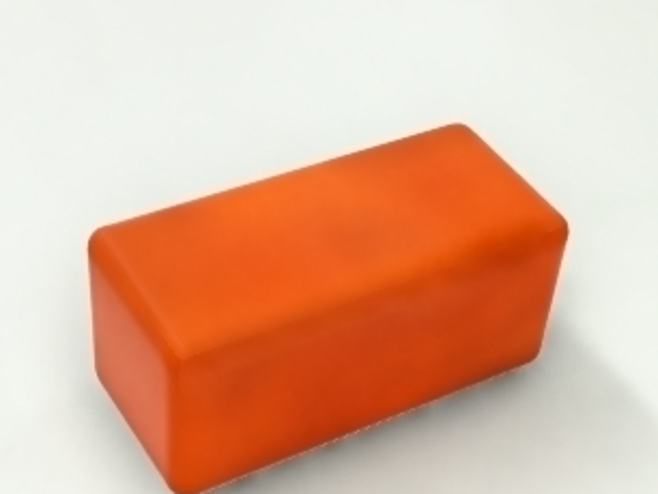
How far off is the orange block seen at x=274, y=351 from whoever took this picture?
Approximately 18.0 cm
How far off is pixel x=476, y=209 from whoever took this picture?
Approximately 19.8 cm
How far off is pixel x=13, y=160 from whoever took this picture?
Approximately 24.7 cm
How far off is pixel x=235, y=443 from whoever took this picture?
Approximately 18.7 cm
